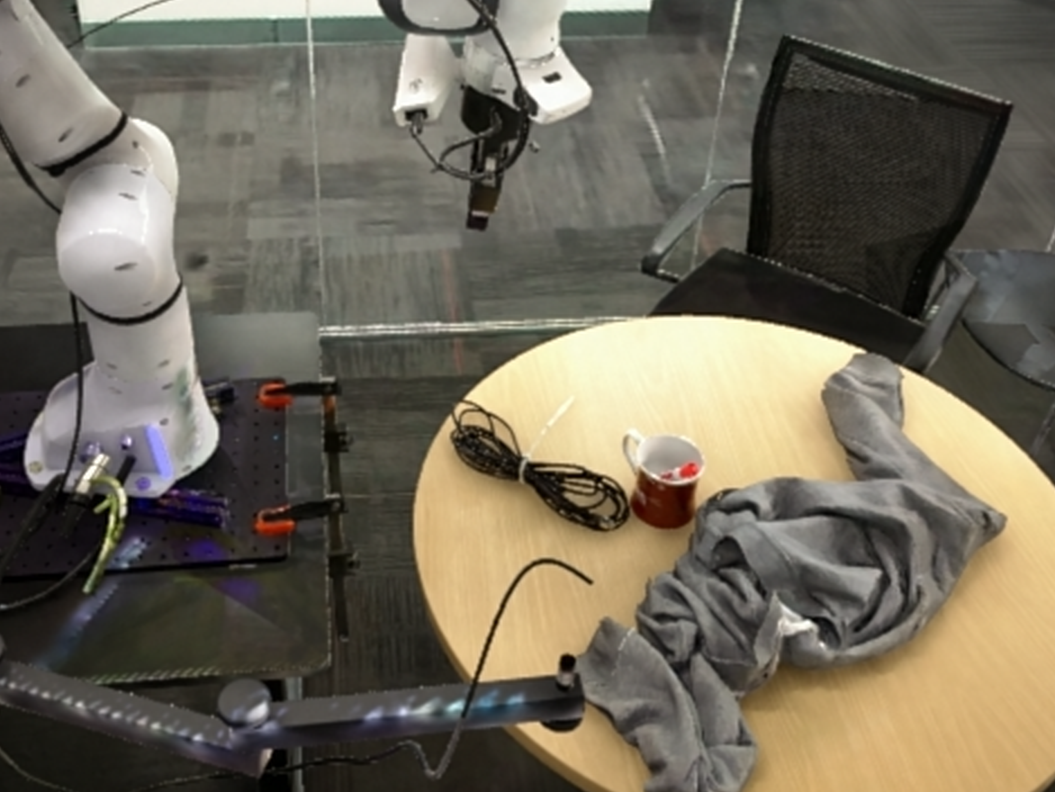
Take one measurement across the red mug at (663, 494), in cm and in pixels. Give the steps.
Real size ≈ 12.7 cm
Endpoints: (663, 434), (663, 528)
Size in the image = 528 - 434 = 94 px
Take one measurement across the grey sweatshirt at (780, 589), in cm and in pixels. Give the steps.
Real size ≈ 28.1 cm
Endpoints: (697, 506), (854, 663)
Size in the image = √((854 - 697)² + (663 - 506)²) = 222 px
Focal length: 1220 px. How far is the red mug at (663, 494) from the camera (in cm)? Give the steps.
Depth = focal length × real size / size in the image = 1220 × 12.7 / 94 = 164.8 cm
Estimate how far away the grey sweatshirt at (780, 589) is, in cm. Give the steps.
Depth = focal length × real size / size in the image = 1220 × 28.1 / 222 = 154.4 cm
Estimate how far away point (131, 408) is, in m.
1.363
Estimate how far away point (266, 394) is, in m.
1.569
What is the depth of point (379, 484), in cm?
274.6
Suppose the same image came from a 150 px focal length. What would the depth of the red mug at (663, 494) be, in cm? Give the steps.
Depth = focal length × real size / size in the image = 150 × 12.7 / 94 = 20.3 cm
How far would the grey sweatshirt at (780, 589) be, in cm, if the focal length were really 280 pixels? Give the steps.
Depth = focal length × real size / size in the image = 280 × 28.1 / 222 = 35.4 cm
